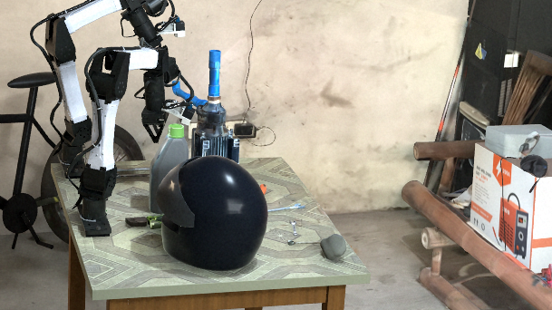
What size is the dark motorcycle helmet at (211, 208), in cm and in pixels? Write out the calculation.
Physical size ~ 29.4 cm
Edges: (204, 156), (221, 270)
Size in pixels = sqrt((221 - 204)**2 + (270 - 156)**2) = 115 px
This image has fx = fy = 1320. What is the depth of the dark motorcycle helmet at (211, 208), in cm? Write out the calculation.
Depth = focal length * physical size / size in pixels = 1320 * 29.4 / 115 = 337.5 cm
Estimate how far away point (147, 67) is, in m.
3.670
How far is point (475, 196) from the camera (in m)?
4.920
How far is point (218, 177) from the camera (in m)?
3.310
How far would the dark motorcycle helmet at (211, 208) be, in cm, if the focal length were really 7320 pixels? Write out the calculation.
Depth = focal length * physical size / size in pixels = 7320 * 29.4 / 115 = 1871.4 cm
